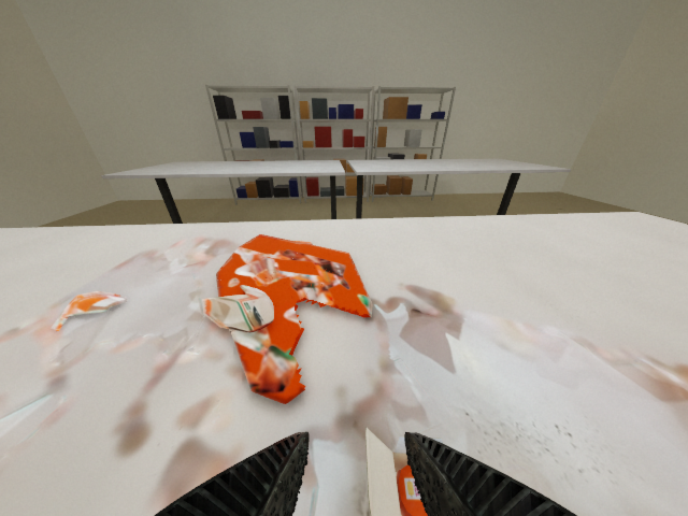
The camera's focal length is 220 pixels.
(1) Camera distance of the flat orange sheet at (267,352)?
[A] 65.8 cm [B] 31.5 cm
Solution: [B]
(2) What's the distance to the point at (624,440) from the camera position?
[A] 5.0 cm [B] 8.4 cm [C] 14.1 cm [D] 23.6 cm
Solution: [D]
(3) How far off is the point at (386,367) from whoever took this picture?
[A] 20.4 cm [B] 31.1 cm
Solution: [B]
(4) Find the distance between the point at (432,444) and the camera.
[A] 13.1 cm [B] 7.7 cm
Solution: [B]
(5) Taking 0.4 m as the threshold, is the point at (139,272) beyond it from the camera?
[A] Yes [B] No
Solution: [A]
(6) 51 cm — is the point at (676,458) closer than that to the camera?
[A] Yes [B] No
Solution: [A]
